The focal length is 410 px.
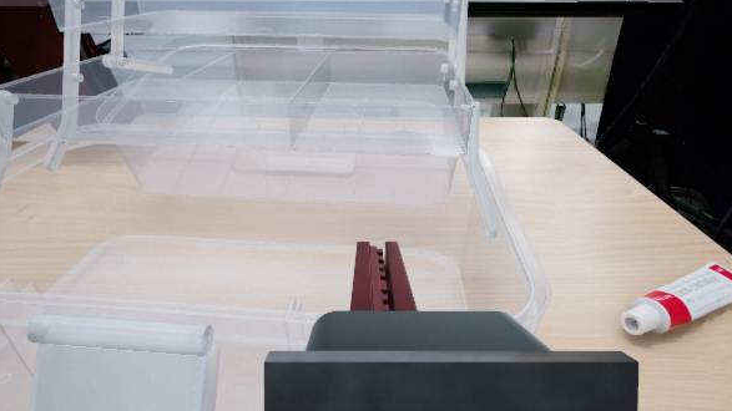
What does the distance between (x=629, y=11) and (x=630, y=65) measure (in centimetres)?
23.6

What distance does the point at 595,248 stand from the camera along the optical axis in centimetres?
35.6

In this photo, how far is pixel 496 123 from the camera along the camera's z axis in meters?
0.626

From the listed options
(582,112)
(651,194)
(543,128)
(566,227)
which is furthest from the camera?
(582,112)

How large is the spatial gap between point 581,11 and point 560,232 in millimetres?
1018

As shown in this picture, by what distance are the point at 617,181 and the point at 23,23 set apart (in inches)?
26.22

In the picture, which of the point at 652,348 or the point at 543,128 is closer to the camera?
the point at 652,348

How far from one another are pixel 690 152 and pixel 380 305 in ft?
5.887

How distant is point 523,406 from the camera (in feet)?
0.099

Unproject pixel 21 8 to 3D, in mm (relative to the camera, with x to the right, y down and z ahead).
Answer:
(-354, -203, 409)

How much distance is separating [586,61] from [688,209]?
0.625 metres

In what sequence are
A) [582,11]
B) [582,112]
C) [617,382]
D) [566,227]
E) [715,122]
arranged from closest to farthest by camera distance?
[617,382], [566,227], [582,11], [715,122], [582,112]

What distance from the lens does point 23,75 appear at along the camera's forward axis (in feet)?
1.534

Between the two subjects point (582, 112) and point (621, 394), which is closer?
point (621, 394)

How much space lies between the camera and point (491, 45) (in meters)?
1.486

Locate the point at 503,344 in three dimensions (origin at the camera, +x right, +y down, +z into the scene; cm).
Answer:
(1.2, 1.2, 3.7)

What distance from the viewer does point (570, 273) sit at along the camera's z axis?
12.87 inches

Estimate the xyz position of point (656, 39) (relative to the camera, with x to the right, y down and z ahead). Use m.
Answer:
(0.892, -0.512, 1.276)

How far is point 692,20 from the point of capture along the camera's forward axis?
3.606 feet

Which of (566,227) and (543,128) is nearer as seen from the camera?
(566,227)

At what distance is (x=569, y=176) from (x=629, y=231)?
11.1 cm

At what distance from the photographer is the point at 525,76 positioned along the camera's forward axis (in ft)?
5.076

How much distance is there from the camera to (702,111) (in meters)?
1.391
